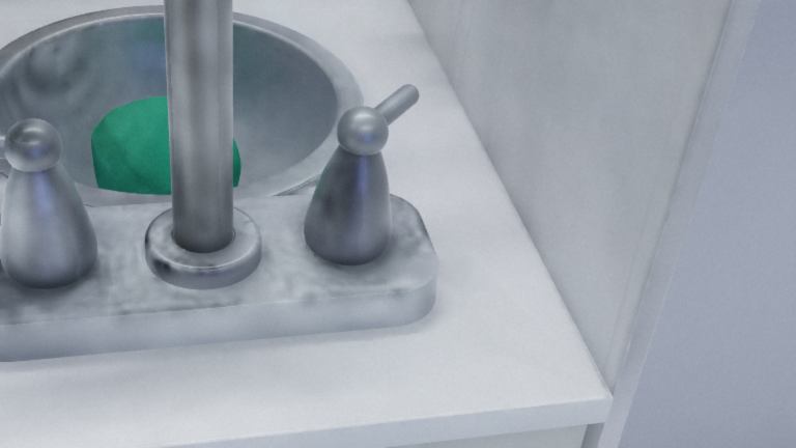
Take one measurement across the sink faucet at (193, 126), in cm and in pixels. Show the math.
Actual size ≈ 1.9 cm
Edge pixels: (169, 126), (233, 126)
Size in pixels = 233 − 169 = 64 px
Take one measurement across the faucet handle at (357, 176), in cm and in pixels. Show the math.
Actual size ≈ 5.5 cm
Edge pixels: (340, 264), (372, 107)
Size in pixels = √((372 − 340)² + (264 − 107)²) = 160 px
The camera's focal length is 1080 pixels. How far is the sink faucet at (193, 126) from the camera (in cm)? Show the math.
Distance from the camera = focal length × actual size ÷ size in pixels = 1080 × 1.9 ÷ 64 = 32.1 cm
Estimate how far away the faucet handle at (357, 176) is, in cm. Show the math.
Distance from the camera = focal length × actual size ÷ size in pixels = 1080 × 5.5 ÷ 160 = 37.1 cm
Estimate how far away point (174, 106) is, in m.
0.322
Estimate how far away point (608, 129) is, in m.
0.340
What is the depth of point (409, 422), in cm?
33.4
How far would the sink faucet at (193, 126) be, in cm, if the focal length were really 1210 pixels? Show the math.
Distance from the camera = focal length × actual size ÷ size in pixels = 1210 × 1.9 ÷ 64 = 35.9 cm
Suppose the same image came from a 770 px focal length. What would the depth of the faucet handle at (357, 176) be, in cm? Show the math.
Distance from the camera = focal length × actual size ÷ size in pixels = 770 × 5.5 ÷ 160 = 26.5 cm
